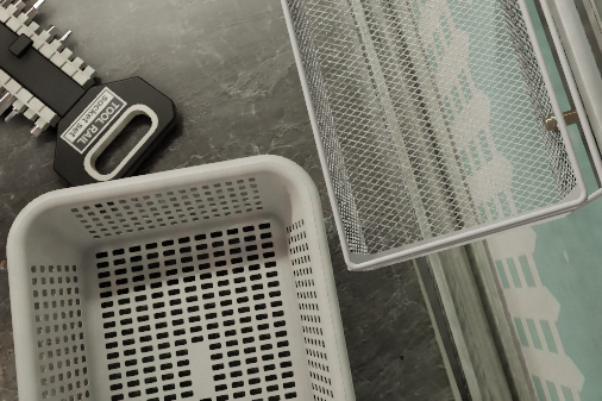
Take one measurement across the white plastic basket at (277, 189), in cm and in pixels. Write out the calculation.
True span ≈ 26.9 cm
Edges: (10, 302), (332, 275)
Apparent span = √((332 - 10)² + (302 - 275)²) = 323 px
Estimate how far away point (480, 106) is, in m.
0.731
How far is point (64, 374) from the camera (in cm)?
70.2
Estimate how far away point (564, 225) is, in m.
0.591
